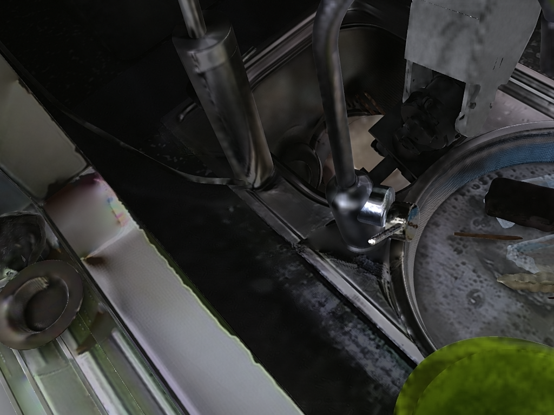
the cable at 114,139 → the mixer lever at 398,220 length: 358 millimeters
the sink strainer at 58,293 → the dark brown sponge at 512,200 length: 477 millimeters
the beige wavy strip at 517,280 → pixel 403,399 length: 223 millimeters
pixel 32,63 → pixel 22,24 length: 118 millimeters
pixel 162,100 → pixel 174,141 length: 84 millimeters
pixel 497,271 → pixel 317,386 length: 231 millimeters
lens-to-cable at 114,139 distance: 658 millimeters
